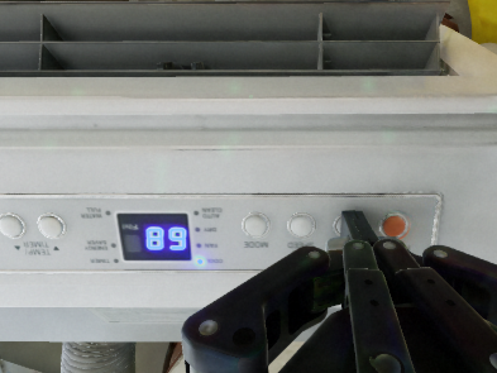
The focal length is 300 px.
Input: What's the sideways correction so the jaws line up with the surface at (275, 114)?
Output: left: 4.2 centimeters
Input: Side offset from my fingertips to the surface at (430, 132)?
Output: right: 4.4 centimeters
Input: how far do I still have to push forward to be even with the surface at (275, 114)
Output: 2.0 centimeters
Input: vertical distance from gripper axis to the surface at (430, 132) (end-effector frame)?
Output: up: 5.1 centimeters
Input: By how much should the gripper move forward to bring its tips level with the surface at (430, 132)?
Output: 1.5 centimeters
